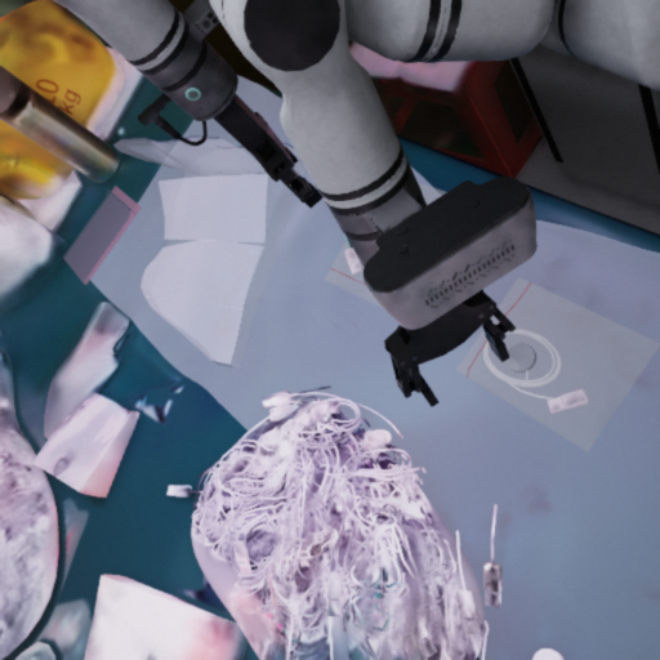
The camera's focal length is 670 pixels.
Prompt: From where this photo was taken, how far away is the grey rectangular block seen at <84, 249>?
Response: 1084 mm

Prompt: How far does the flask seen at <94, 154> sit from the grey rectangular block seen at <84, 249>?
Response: 161 mm

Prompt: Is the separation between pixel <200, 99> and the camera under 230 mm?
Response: no

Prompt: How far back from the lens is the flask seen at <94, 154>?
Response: 1102 mm

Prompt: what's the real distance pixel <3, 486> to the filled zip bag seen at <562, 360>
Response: 755 mm

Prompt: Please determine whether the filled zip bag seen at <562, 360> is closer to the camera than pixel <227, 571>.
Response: yes

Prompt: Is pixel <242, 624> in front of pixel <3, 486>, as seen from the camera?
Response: yes

